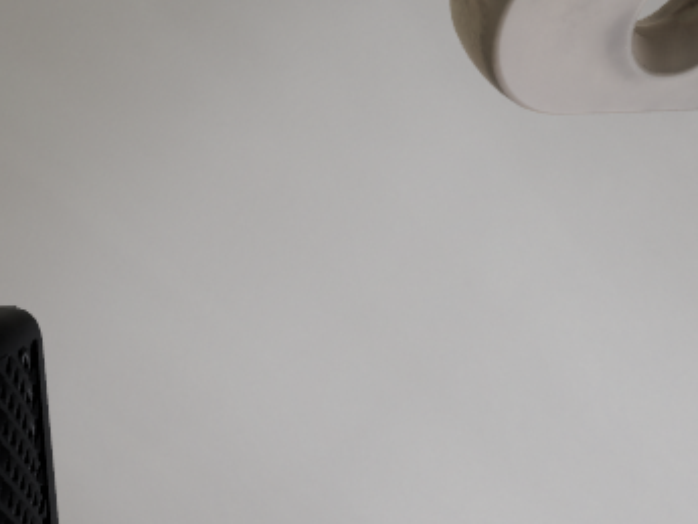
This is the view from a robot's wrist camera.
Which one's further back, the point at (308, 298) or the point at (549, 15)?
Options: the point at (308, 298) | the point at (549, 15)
the point at (308, 298)
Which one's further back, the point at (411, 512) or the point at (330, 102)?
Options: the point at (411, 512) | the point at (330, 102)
the point at (411, 512)
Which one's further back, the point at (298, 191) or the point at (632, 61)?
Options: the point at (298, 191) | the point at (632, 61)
the point at (298, 191)
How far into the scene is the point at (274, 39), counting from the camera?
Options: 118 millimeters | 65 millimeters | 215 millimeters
215 millimeters
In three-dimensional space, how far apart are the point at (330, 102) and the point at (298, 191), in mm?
15 millimeters
